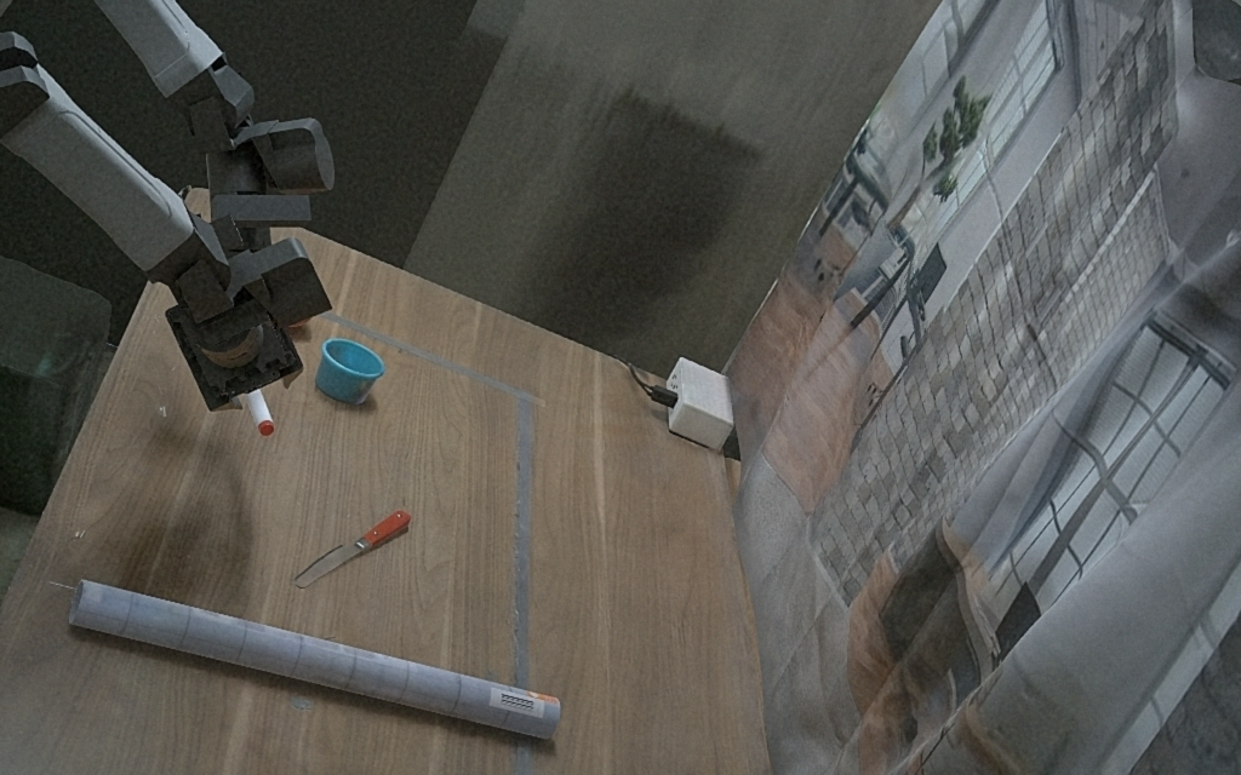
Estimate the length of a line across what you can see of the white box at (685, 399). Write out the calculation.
Real size: about 10.9 cm
Opposite edges: (654, 385), (733, 420)
Size in the image = sqrt((733 - 654)^2 + (420 - 385)^2) = 86 px
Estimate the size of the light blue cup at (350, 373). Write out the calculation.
Real size: about 6.4 cm
Opposite edges: (321, 359), (373, 385)
Size in the image = sqrt((373 - 321)^2 + (385 - 359)^2) = 58 px
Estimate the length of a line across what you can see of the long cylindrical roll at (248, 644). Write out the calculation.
Real size: about 45.1 cm
Opposite edges: (72, 600), (558, 722)
Size in the image = sqrt((558 - 72)^2 + (722 - 600)^2) = 501 px
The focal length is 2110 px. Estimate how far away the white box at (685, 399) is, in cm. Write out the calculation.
Distance = focal length * real size / size in the image = 2110 * 10.9 / 86 = 267.4 cm
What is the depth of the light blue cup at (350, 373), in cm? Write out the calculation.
Distance = focal length * real size / size in the image = 2110 * 6.4 / 58 = 232.8 cm
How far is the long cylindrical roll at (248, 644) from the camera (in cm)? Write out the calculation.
Distance = focal length * real size / size in the image = 2110 * 45.1 / 501 = 189.9 cm
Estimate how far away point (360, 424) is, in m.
2.318
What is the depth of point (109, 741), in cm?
168.2
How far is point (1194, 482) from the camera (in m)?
1.555
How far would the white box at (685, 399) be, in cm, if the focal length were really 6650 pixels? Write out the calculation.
Distance = focal length * real size / size in the image = 6650 * 10.9 / 86 = 842.8 cm
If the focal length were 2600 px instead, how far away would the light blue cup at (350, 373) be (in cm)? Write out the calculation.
Distance = focal length * real size / size in the image = 2600 * 6.4 / 58 = 286.9 cm
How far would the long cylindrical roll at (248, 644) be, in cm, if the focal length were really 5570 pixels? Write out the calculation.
Distance = focal length * real size / size in the image = 5570 * 45.1 / 501 = 501.4 cm
